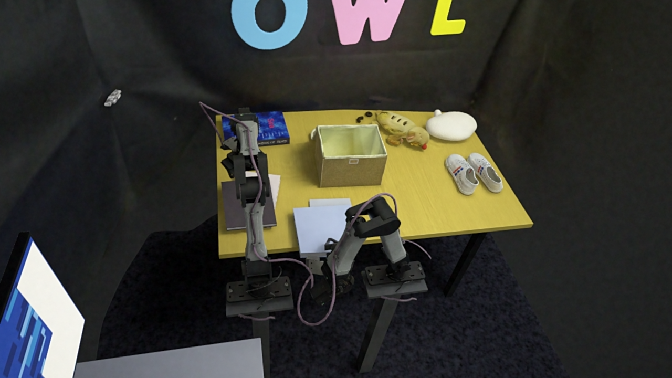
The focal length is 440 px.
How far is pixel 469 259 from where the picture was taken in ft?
6.87

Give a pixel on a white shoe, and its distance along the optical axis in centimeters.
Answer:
[463, 179], 182.8 centimeters

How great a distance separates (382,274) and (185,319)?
3.731 feet

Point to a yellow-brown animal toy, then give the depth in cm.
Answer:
(390,125), 202.6 cm

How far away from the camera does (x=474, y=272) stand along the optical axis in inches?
97.27

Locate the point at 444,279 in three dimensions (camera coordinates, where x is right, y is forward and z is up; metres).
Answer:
(0.602, 2.419, -0.501)

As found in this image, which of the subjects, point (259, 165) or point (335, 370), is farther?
point (335, 370)

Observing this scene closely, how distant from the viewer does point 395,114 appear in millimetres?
2060

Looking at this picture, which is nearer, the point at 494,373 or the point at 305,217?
the point at 305,217

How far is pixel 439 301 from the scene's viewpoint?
7.606 feet

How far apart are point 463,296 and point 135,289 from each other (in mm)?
1699

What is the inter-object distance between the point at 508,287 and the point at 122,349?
1.99 m

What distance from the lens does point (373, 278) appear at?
146.8 centimetres

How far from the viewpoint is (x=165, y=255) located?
7.699 ft

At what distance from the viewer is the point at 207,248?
2406 millimetres

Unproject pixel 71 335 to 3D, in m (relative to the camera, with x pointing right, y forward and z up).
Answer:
(-0.611, 1.010, -0.339)

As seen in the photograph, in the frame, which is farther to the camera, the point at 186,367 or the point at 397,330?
the point at 397,330

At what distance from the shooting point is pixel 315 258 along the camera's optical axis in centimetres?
143.5

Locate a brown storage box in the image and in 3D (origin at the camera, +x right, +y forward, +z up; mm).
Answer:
(353, 166), at (67, 1721, 88)

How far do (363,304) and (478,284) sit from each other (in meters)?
0.66
